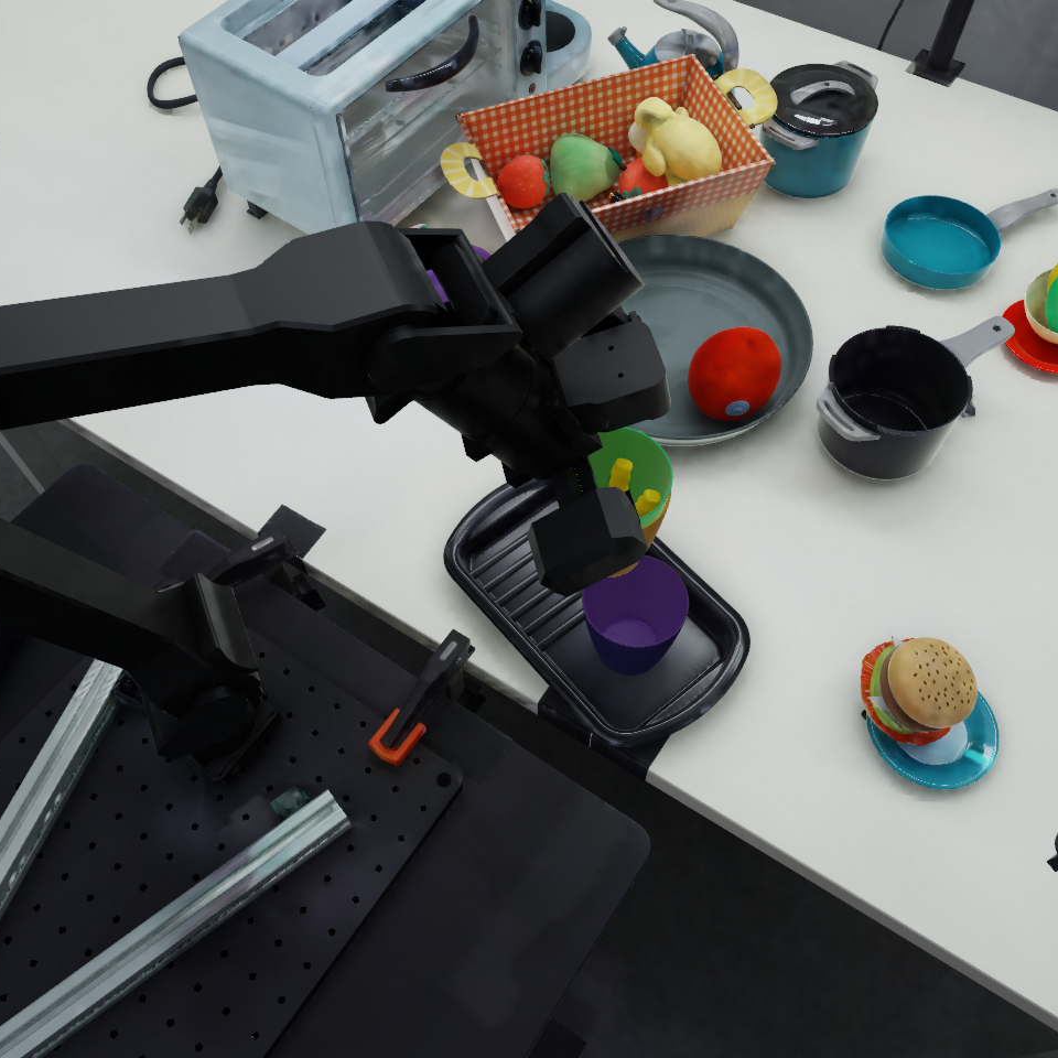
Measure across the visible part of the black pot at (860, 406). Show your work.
Physical size ≈ 11.4 cm
Edges: (845, 342), (959, 415)
Size in pixels = √((959 − 845)² + (415 − 342)²) = 135 px
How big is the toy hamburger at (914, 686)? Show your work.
Physical size ≈ 8.0 cm
Edges: (872, 721), (959, 651)
Size in pixels = √((959 − 872)² + (721 − 651)²) = 112 px
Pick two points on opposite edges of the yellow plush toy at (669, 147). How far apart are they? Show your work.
Physical size ≈ 6.4 cm
Edges: (648, 169), (696, 121)
Size in pixels = √((696 − 648)² + (169 − 121)²) = 68 px
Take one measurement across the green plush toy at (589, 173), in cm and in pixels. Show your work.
Physical size ≈ 6.9 cm
Edges: (551, 156), (613, 184)
Size in pixels = √((613 − 551)² + (184 − 156)²) = 68 px
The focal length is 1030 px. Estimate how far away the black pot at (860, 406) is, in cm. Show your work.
Depth = focal length × physical size ÷ size in pixels = 1030 × 11.4 ÷ 135 = 87.0 cm
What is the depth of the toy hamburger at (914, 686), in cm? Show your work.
Depth = focal length × physical size ÷ size in pixels = 1030 × 8.0 ÷ 112 = 73.6 cm
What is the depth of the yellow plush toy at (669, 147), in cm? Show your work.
Depth = focal length × physical size ÷ size in pixels = 1030 × 6.4 ÷ 68 = 96.9 cm
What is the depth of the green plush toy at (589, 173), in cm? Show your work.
Depth = focal length × physical size ÷ size in pixels = 1030 × 6.9 ÷ 68 = 104.5 cm
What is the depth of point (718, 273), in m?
1.027
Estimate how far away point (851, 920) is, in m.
1.457
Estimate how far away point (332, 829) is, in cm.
71.0
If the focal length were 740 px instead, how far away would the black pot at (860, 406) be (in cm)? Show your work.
Depth = focal length × physical size ÷ size in pixels = 740 × 11.4 ÷ 135 = 62.5 cm
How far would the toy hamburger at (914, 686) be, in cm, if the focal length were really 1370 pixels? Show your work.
Depth = focal length × physical size ÷ size in pixels = 1370 × 8.0 ÷ 112 = 97.9 cm
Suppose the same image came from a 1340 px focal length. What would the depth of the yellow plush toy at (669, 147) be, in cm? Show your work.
Depth = focal length × physical size ÷ size in pixels = 1340 × 6.4 ÷ 68 = 126.1 cm
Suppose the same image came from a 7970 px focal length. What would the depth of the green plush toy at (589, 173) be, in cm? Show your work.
Depth = focal length × physical size ÷ size in pixels = 7970 × 6.9 ÷ 68 = 808.7 cm
